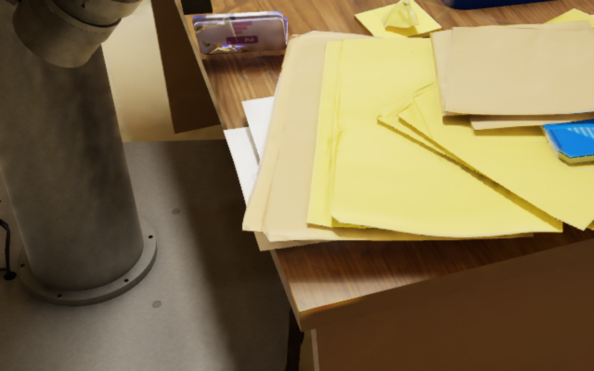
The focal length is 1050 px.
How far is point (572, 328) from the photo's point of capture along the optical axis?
1.04 meters

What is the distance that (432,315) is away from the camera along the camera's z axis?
970 millimetres

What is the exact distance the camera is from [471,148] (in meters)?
0.96

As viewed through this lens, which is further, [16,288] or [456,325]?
[16,288]

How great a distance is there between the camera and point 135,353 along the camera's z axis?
1.31m

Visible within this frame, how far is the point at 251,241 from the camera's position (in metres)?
1.46

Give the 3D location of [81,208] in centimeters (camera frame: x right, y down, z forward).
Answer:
(-26.9, 2.8, 130.8)

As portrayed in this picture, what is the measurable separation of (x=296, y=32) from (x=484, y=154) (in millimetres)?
365

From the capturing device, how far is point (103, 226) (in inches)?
52.85

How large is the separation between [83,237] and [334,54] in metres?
0.43

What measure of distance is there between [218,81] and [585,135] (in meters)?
0.41

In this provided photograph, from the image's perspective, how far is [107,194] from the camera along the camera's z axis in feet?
4.34

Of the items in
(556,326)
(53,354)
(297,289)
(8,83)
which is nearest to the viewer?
(297,289)

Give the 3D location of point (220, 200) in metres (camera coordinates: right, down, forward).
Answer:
(-0.112, 0.022, 1.535)

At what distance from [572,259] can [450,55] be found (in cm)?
25.2

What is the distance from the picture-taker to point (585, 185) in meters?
0.91
